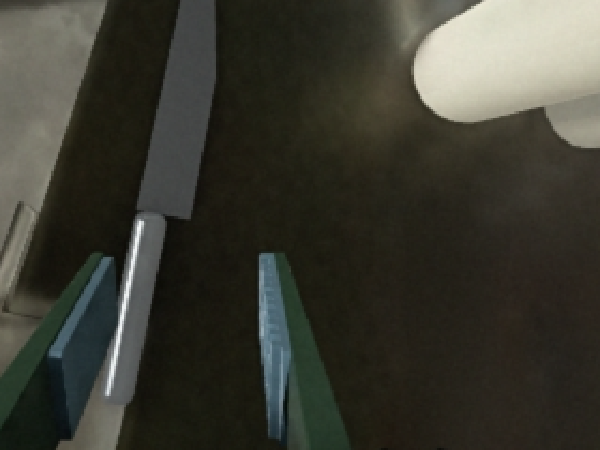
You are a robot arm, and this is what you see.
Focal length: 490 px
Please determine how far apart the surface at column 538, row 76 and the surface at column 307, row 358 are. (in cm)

22.6 centimetres

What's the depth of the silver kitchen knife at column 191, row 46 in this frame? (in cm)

29.8 centimetres

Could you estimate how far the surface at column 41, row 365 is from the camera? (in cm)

9.5 centimetres

